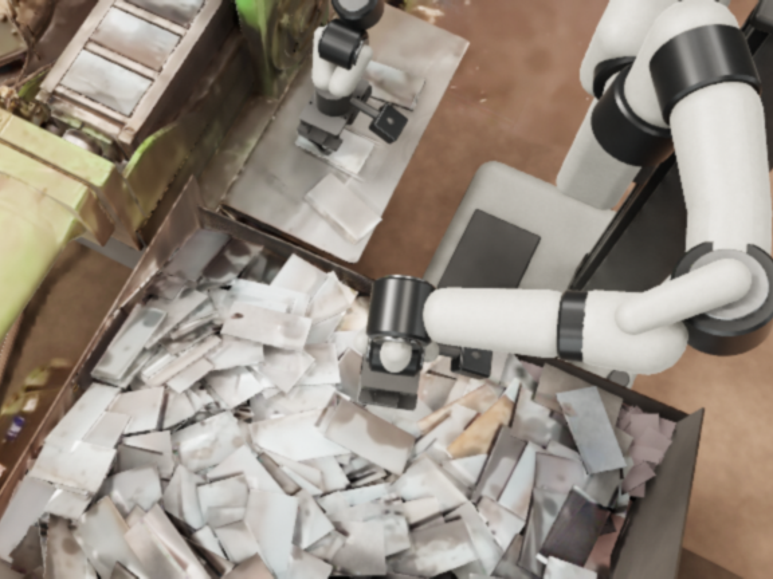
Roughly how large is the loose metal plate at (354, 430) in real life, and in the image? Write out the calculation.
Actual size ≈ 11.5 cm
Edge pixels: (332, 416), (408, 456)
Apparent size = sqrt((408 - 332)^2 + (456 - 416)^2) = 86 px
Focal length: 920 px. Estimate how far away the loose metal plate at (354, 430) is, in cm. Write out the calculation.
Distance from the camera = focal length * actual size / apparent size = 920 * 11.5 / 86 = 123.0 cm
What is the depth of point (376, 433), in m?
1.24
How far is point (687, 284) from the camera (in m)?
0.76
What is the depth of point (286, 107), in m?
1.50
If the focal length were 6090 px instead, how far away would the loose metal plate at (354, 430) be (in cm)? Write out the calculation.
Distance from the camera = focal length * actual size / apparent size = 6090 * 11.5 / 86 = 814.4 cm
